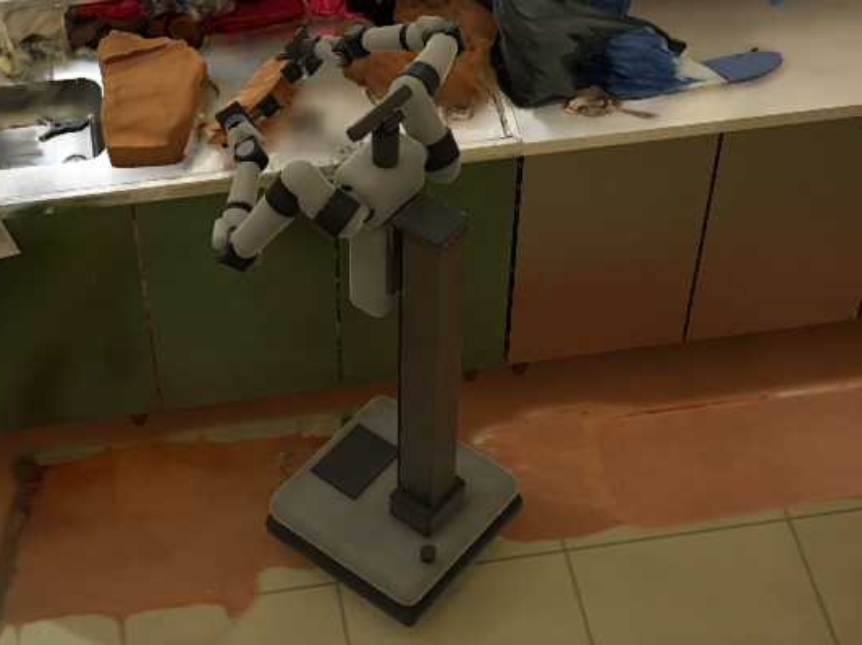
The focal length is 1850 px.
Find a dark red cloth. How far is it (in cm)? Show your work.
Location: (283, 15)
Endpoints: (207, 21), (305, 7)
Size in the image = √((305 - 207)² + (21 - 7)²) = 99 px
True size ≈ 25.3 cm
Depth = focal length · true size / size in the image = 1850 · 25.3 / 99 = 472.8 cm
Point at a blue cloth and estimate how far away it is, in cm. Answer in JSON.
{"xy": [634, 65], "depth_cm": 447.0}
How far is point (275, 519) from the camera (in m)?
4.756
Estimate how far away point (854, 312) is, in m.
5.112
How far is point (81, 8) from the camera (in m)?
4.665
